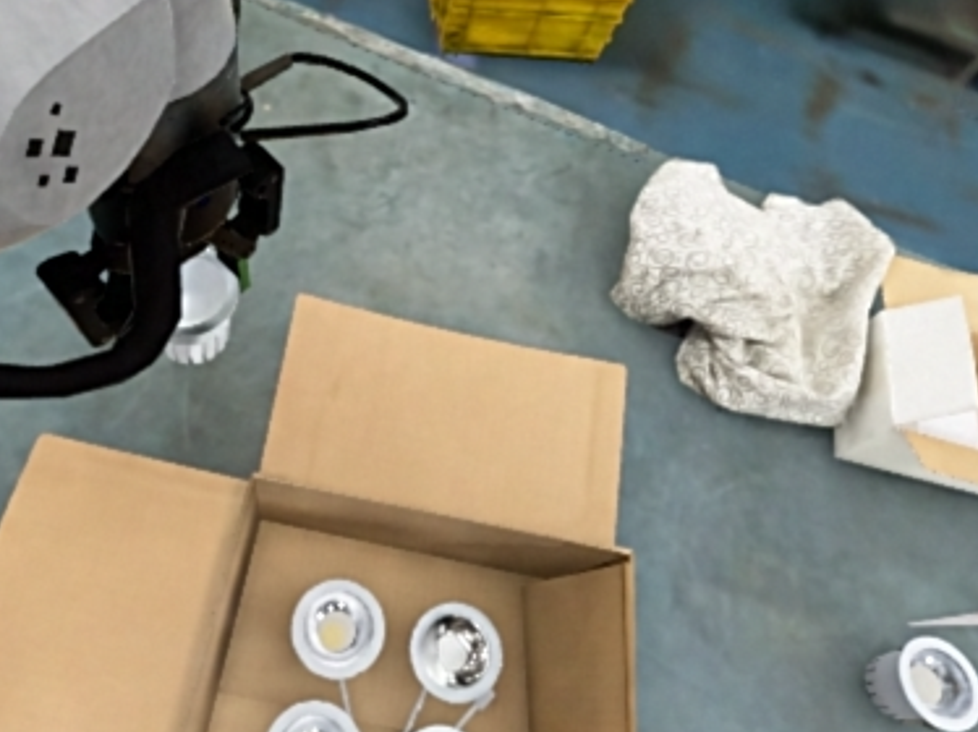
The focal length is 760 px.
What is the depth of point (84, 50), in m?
0.19
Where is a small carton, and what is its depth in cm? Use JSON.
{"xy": [937, 328], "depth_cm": 66.8}
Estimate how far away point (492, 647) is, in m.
0.54
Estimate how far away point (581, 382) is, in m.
0.53
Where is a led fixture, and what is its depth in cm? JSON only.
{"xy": [440, 662], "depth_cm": 55.0}
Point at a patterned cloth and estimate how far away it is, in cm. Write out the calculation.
Location: (738, 299)
Edge pixels: (623, 261), (868, 324)
Span in the image = √((868 - 623)² + (324 - 261)²) = 253 px
Real span ≈ 23.0 cm
Distance = focal length × real span / span in the image = 760 × 23.0 / 253 = 69.1 cm
